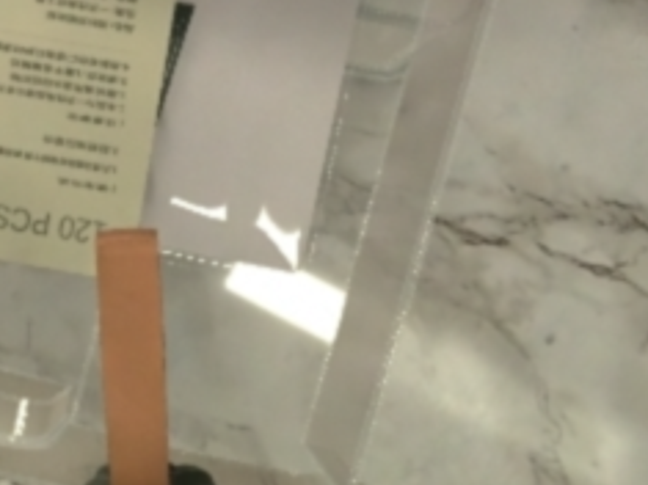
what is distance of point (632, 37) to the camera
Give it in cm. 32.9 cm
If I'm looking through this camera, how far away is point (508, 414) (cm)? 32.2 cm
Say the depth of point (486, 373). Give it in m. 0.321 m
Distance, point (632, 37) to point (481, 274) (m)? 0.098 m
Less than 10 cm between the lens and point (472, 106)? no
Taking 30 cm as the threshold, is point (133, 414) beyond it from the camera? no
